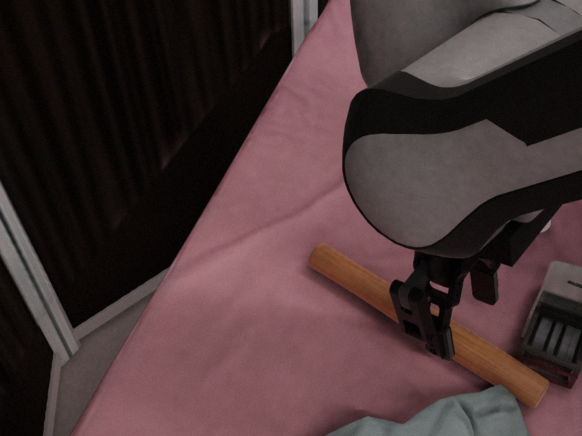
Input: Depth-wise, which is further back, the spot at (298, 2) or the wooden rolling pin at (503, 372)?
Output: the spot at (298, 2)
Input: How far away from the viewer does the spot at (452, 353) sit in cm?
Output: ~61.8 cm
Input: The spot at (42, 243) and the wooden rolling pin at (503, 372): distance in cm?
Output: ~90.7 cm
